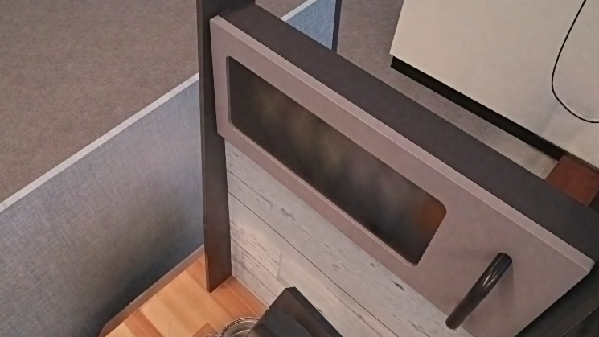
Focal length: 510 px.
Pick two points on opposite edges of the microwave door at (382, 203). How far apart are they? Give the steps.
Real size ≈ 31.5 cm
Edge pixels: (214, 94), (544, 309)
Size in the image = √((544 − 214)² + (309 − 94)²) = 394 px
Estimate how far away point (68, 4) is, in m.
2.10
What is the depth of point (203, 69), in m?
0.46
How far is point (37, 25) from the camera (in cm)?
200.5
